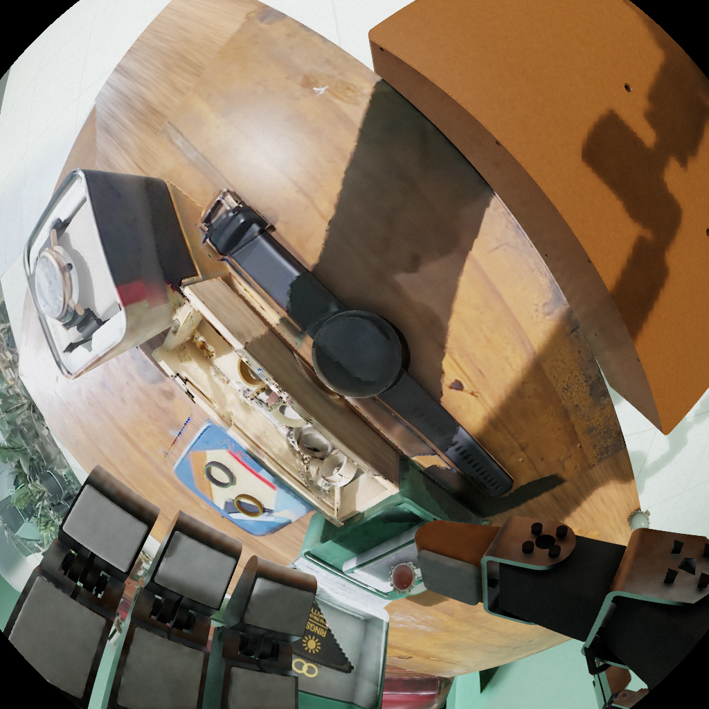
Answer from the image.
Input: How far away does the black smartwatch at (371, 361) sit from the point where this was shot?
Output: 15.2 cm
Input: From this vantage point, how far off is the orange stone ring at (401, 573)?
Output: 15.4 cm
Input: If I drew a straight line from the round watch at (59, 306) to point (191, 48), how long would it be?
Output: 17.6 cm
Input: Range to point (670, 234)?
Output: 18.1 cm
Input: Tell me if the round watch at (59, 306) is farther away than point (155, 175). Write 1 for yes and 0 for no.
Output: 0
Input: From this vantage point, how far off is the pink stone ring at (274, 398)?
Output: 16.2 cm
Input: Find the depth of point (191, 48).
Output: 10.7 cm
